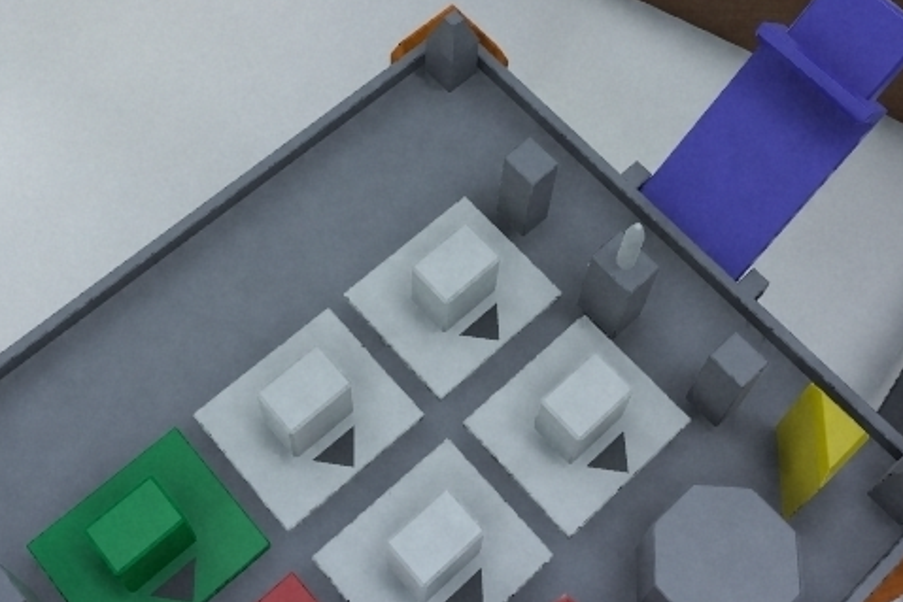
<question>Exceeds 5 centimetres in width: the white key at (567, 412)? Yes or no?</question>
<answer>no</answer>
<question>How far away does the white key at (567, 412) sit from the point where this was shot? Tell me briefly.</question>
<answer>It's 23.4 centimetres away.</answer>
